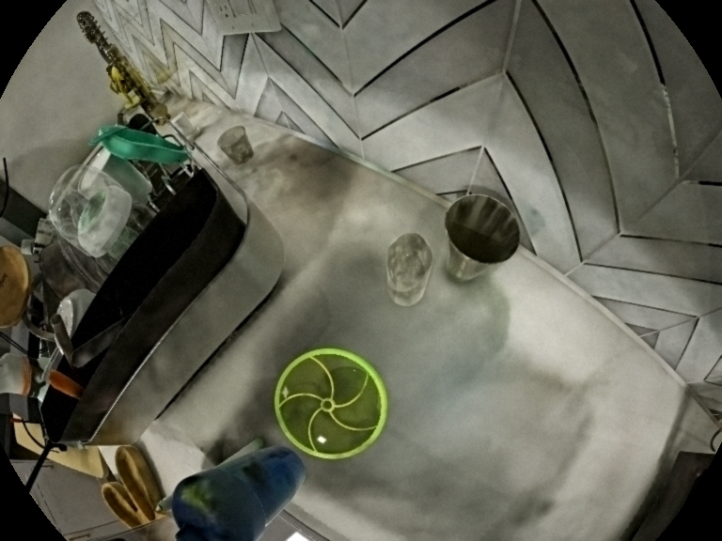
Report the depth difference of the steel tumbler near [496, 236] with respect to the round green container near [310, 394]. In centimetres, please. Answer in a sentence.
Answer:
How much farther the steel tumbler near [496, 236] is than the round green container near [310, 394] from the camera: 6.3 cm.
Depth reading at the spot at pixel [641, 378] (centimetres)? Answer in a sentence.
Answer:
The distance between the lens and the spot at pixel [641, 378] is 20.0 cm.
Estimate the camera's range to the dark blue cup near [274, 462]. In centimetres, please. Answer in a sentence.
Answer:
The dark blue cup near [274, 462] appears at a camera distance of 18.7 cm.
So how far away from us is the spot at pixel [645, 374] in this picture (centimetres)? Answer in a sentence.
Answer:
From the viewpoint of this photo, the spot at pixel [645, 374] is 20.0 cm away.
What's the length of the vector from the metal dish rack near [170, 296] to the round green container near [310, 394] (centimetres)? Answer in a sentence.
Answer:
The 3D distance between the metal dish rack near [170, 296] and the round green container near [310, 394] comes to 11.3 cm.
